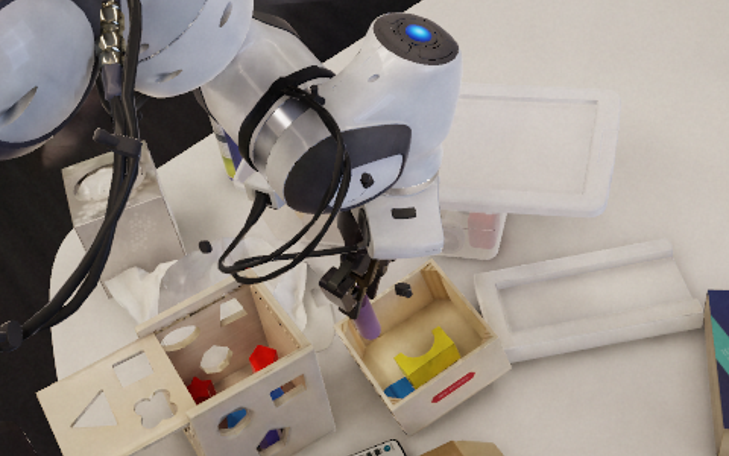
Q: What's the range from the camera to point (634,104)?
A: It's about 1.43 meters away.
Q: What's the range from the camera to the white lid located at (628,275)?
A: It's about 1.21 meters away.
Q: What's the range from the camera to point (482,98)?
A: It's about 1.29 meters away.
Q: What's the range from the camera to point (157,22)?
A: It's about 0.57 meters away.
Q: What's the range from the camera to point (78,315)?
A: It's about 1.30 meters away.
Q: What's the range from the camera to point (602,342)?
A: It's about 1.16 meters away.
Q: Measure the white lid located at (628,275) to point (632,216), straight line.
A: It comes to 0.11 meters.
